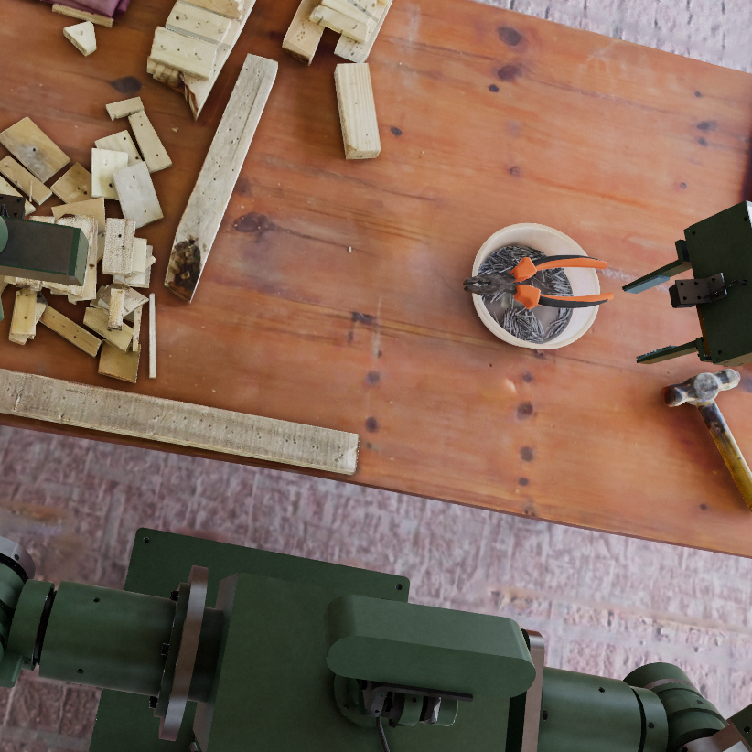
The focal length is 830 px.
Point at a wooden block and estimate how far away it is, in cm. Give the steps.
Position in the image: (204, 15)
Opposite edges: (171, 12), (234, 44)
Size in pixels = sqrt((234 - 171)^2 + (44 - 12)^2) = 71 px
True size: about 9.3 cm
Depth = focal length * true size / size in pixels = 830 * 9.3 / 71 = 108.7 cm
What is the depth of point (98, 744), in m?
1.391
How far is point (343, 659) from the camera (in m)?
0.595
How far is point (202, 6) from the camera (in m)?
1.119
